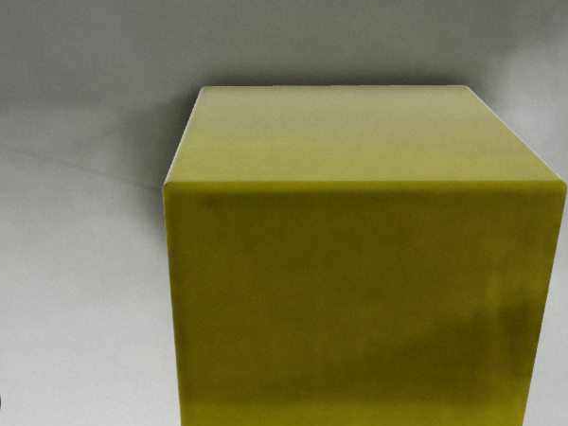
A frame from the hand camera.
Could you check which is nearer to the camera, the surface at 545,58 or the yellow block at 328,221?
the yellow block at 328,221

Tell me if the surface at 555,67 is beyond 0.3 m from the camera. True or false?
false

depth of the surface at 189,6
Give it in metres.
roughly 0.122 m

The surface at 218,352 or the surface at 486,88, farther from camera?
the surface at 486,88

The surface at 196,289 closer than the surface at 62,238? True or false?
true

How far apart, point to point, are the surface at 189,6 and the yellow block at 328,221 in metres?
roughly 0.057 m

